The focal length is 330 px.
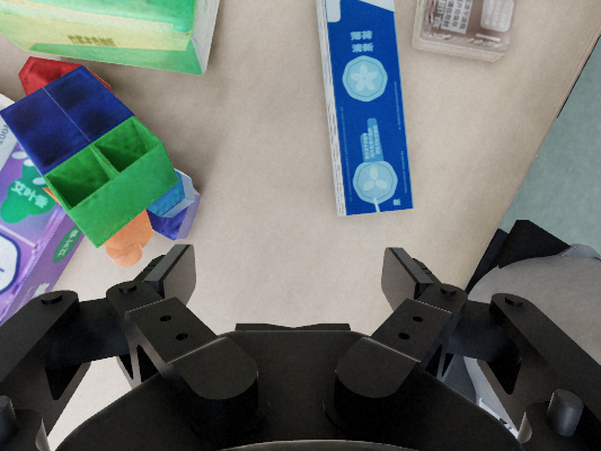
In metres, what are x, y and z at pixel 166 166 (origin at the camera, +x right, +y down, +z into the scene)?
(-0.082, -0.036, 0.203)

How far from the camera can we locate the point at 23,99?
226mm

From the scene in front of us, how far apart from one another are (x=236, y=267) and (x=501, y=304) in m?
0.230

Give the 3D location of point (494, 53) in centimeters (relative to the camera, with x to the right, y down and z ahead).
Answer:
(17.2, -15.2, 28.9)

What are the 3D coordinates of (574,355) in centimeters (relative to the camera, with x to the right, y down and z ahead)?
(6.6, 3.1, 7.8)

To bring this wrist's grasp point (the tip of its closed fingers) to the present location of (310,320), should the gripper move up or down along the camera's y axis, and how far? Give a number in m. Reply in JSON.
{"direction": "down", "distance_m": 0.070}

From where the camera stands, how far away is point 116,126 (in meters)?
0.206

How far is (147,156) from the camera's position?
0.624ft

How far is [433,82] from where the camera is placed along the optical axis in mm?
302

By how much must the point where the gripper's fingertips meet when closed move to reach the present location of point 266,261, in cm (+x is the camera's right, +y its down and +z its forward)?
(-2.5, 1.6, 14.1)

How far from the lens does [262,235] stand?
0.297 meters

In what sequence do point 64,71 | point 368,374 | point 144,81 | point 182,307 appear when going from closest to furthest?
point 368,374 < point 182,307 < point 64,71 < point 144,81

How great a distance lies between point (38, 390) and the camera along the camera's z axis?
7.8cm

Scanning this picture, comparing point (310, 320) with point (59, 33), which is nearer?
point (59, 33)

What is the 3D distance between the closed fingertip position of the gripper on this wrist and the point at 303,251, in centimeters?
14.3

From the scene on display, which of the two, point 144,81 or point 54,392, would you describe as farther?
point 144,81

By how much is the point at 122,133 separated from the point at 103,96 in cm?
3.7

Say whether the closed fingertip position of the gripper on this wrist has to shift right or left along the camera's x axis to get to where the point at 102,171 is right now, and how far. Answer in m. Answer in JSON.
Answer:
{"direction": "left", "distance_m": 0.120}

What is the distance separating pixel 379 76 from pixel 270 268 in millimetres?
184

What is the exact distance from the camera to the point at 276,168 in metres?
0.297

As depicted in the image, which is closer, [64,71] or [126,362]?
[126,362]

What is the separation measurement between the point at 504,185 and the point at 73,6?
0.363 metres

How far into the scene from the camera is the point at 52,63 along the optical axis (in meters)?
0.250

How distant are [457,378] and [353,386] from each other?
0.289 meters

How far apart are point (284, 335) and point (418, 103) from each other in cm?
28.2

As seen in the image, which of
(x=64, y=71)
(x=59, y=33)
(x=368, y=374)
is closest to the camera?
(x=368, y=374)

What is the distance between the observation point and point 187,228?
0.932 feet
